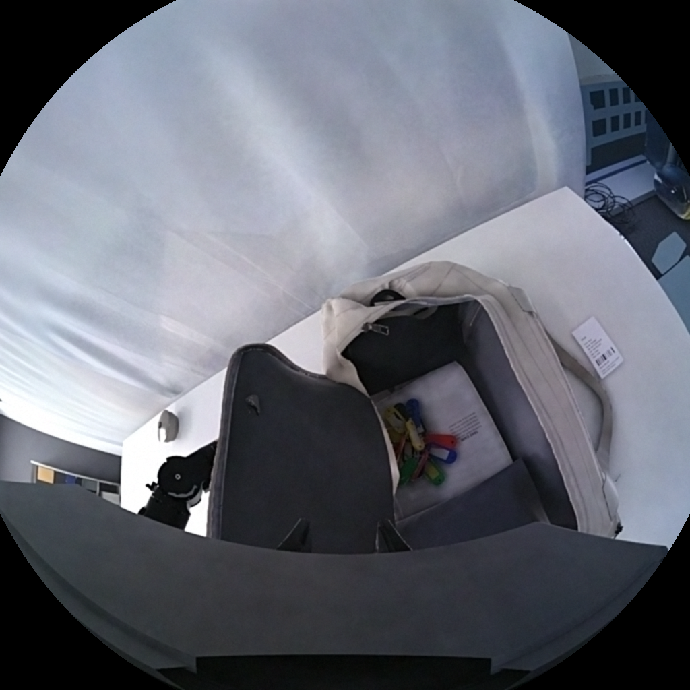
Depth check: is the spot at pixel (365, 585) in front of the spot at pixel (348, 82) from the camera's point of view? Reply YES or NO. YES
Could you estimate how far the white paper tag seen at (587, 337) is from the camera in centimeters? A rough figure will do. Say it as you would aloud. Twenty-nine centimetres
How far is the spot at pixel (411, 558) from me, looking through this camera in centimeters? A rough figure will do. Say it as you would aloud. Two centimetres
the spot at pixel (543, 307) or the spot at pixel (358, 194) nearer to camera The spot at pixel (543, 307)
